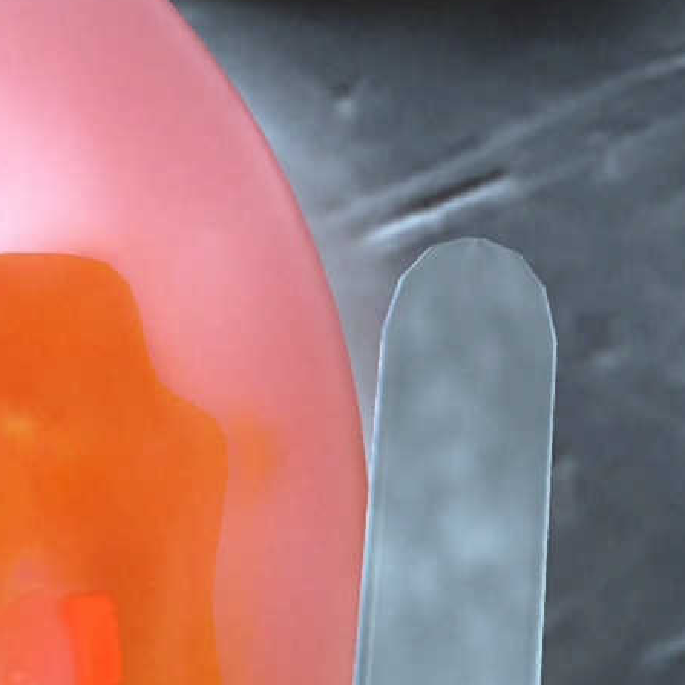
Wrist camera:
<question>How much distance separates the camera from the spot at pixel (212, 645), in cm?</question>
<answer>Around 16.0 cm</answer>
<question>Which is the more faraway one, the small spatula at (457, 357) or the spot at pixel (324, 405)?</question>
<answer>The spot at pixel (324, 405)</answer>
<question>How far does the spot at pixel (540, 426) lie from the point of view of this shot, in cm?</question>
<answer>Around 11.5 cm</answer>
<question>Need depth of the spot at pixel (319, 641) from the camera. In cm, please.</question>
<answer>Around 15.0 cm</answer>
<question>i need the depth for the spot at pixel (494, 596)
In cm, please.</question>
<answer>Around 11.2 cm</answer>
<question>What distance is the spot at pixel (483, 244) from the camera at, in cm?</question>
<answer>Around 11.9 cm</answer>
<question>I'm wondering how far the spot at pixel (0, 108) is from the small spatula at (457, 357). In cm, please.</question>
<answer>Around 9.2 cm</answer>
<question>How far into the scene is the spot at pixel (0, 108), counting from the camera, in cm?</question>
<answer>Around 18.1 cm</answer>
